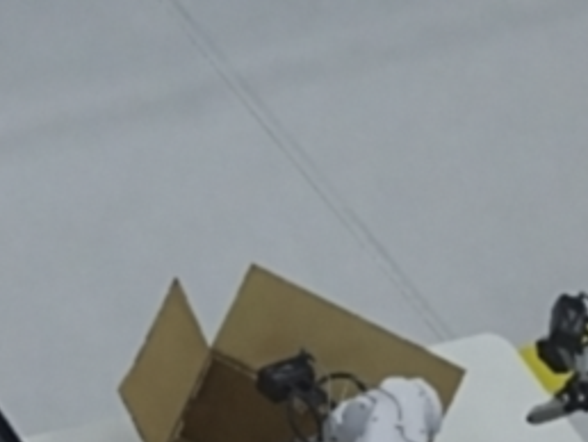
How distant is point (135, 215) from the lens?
19.278 feet

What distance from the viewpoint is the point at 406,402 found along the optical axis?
4.233 m

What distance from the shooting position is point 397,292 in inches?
234.90

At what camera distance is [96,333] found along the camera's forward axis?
222.48 inches

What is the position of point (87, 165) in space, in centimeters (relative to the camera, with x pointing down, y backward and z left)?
(-9.1, -592.1, 33.6)

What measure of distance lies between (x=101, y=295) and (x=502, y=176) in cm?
88.7

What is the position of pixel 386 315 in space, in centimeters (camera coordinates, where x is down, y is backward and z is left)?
(15.3, -591.7, -15.0)

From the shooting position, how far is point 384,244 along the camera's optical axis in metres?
6.039

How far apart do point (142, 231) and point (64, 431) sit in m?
1.245

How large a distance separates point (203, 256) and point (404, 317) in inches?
13.62

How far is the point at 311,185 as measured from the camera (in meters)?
6.081

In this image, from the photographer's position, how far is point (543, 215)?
624.0 cm

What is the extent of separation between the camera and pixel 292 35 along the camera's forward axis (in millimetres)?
6349

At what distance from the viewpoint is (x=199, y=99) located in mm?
6138

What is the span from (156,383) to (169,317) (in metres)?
0.099

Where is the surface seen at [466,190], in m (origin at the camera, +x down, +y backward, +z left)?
(-0.052, -6.215, -0.293)

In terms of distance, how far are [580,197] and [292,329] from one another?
1.790m
